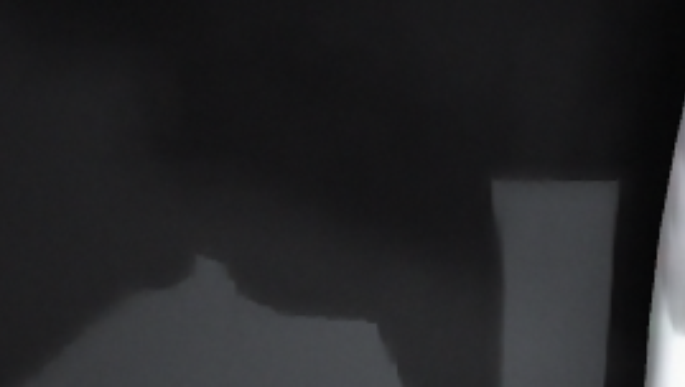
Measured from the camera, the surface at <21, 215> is 192 mm away.
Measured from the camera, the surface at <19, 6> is 187 mm away.
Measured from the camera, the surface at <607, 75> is 185 mm away.
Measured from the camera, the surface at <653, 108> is 185 mm away.
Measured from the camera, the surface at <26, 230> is 193 mm away.
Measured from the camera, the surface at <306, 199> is 190 mm away.
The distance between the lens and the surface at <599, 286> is 190 mm.
